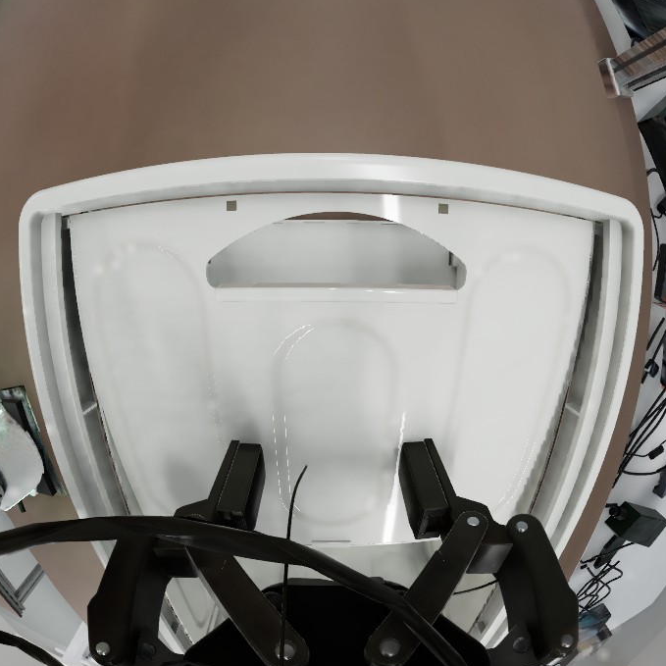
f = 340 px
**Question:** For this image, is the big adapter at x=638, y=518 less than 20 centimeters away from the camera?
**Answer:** No

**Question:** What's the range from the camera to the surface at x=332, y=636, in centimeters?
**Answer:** 7 centimeters

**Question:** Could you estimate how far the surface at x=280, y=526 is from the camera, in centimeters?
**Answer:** 18 centimeters

